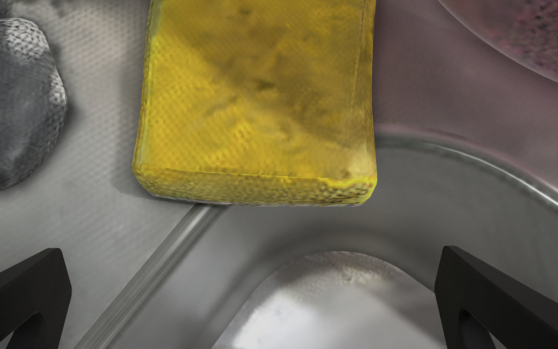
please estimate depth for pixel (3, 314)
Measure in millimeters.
I'd estimate 89 millimeters.
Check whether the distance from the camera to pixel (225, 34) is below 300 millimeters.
Yes.
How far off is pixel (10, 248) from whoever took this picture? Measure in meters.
It's 0.165 meters away.
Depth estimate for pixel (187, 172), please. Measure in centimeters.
About 15.2 centimeters from the camera.
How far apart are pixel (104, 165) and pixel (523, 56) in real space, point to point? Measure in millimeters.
My estimate is 149 millimeters.
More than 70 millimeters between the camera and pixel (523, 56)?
Yes.
